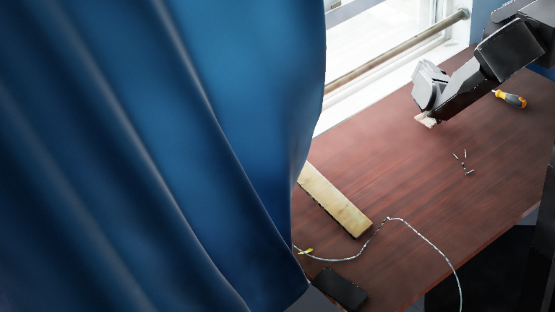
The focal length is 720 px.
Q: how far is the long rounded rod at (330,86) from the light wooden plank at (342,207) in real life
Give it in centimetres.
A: 48 centimeters
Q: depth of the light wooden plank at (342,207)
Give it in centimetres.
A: 217 centimeters
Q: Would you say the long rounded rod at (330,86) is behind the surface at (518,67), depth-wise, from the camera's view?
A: Yes
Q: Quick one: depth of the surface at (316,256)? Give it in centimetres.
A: 210 centimeters
